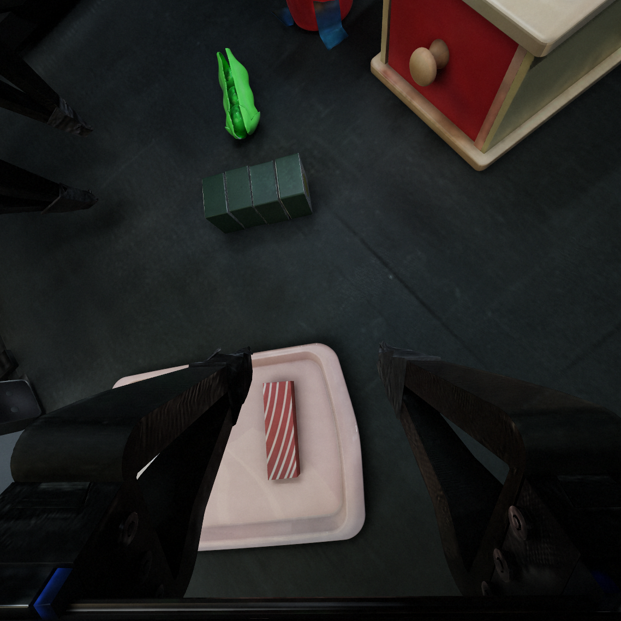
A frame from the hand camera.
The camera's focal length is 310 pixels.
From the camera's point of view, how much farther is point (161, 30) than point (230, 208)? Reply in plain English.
by 10.3 cm
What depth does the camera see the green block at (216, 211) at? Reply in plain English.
About 26.6 cm from the camera.
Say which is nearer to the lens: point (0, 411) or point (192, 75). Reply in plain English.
Should be point (0, 411).
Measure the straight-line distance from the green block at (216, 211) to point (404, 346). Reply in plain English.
Just about 19.5 cm.
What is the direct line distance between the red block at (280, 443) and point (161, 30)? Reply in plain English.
It's about 47.4 cm.
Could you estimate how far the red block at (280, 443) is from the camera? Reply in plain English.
It's 24.6 cm away.
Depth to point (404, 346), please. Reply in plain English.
25.4 cm or so.
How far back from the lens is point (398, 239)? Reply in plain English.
The camera is 27.0 cm from point (398, 239).
